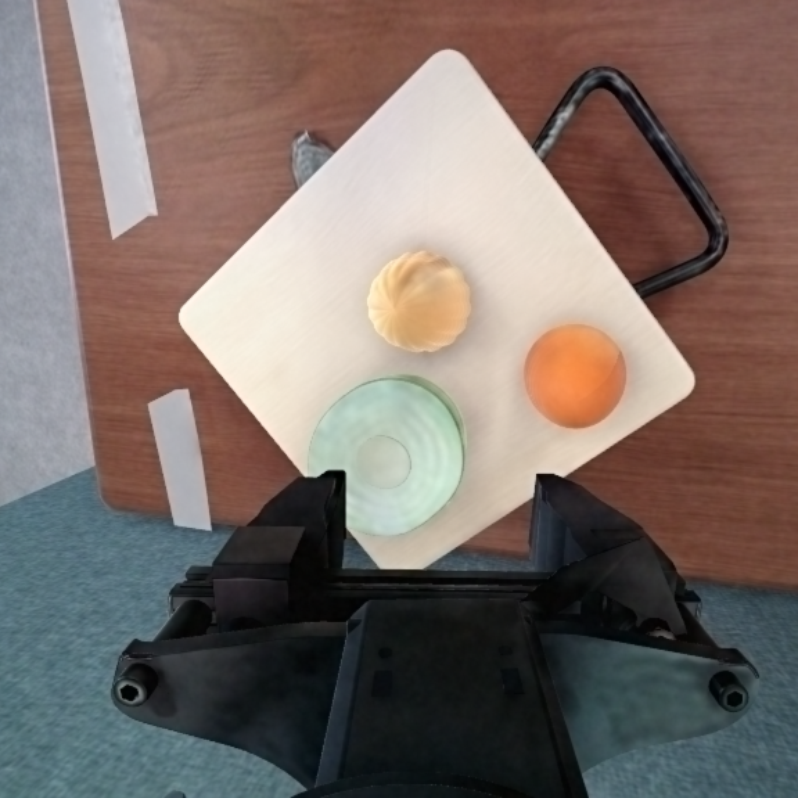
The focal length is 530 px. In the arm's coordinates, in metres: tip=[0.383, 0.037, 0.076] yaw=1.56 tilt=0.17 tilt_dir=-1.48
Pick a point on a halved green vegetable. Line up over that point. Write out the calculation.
Halved green vegetable: pixel (403, 486)
Where the gripper would land: (459, 464)
Offset right in the image ≈ -0.019 m
Offset up in the image ≈ -0.009 m
Image right, in the arm's axes = (cos(yaw), sin(yaw)) = (cos(1.56), sin(1.56)) = (0.011, 1.000)
Image up, in the arm's axes = (-sin(yaw), cos(yaw)) = (-1.000, 0.011)
Move = offset right · image right + offset up · image up = -0.019 · (0.011, 1.000) + (-0.009) · (-1.000, 0.011) = (0.009, -0.019) m
Goal = tip + move = (0.383, 0.037) + (0.009, -0.019) = (0.392, 0.018) m
Length of the move = √(0.009² + (-0.019)²) = 0.021 m
Lined up before moving (within 0.02 m)? 0.021 ≥ 0.02, so no
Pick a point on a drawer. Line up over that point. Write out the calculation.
Drawer: pixel (696, 268)
Where the gripper would land: (459, 464)
Offset right in the image ≈ 0.089 m
Offset up in the image ≈ 0.063 m
Image right, in the arm's axes = (cos(yaw), sin(yaw)) = (cos(1.56), sin(1.56)) = (0.011, 1.000)
Image up, in the arm's axes = (-sin(yaw), cos(yaw)) = (-1.000, 0.011)
Move = offset right · image right + offset up · image up = 0.089 · (0.011, 1.000) + 0.063 · (-1.000, 0.011) = (-0.062, 0.090) m
Goal = tip + move = (0.383, 0.037) + (-0.062, 0.090) = (0.321, 0.127) m
Length of the move = √((-0.062)² + 0.090²) = 0.109 m
Lined up before moving (within 0.02 m)? 0.109 ≥ 0.02, so no
